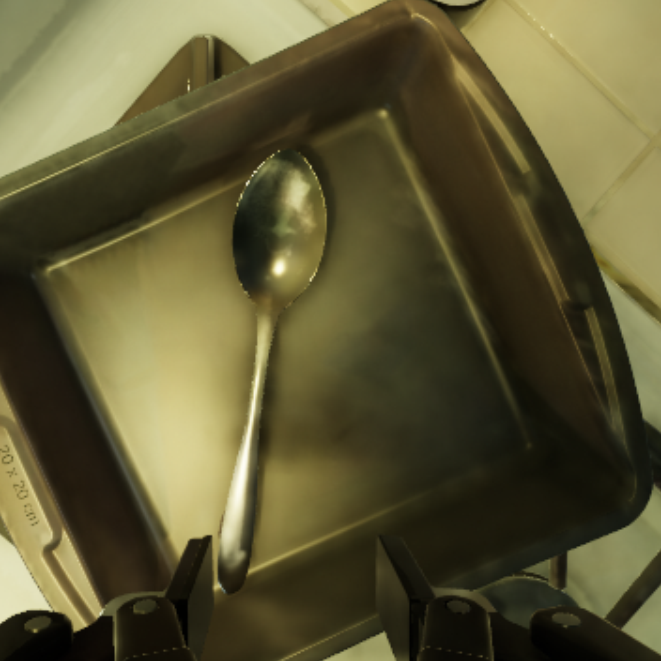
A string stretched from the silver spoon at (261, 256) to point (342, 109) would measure 0.073 meters.
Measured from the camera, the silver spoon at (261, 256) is 0.238 meters away.
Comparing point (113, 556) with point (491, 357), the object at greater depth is point (491, 357).
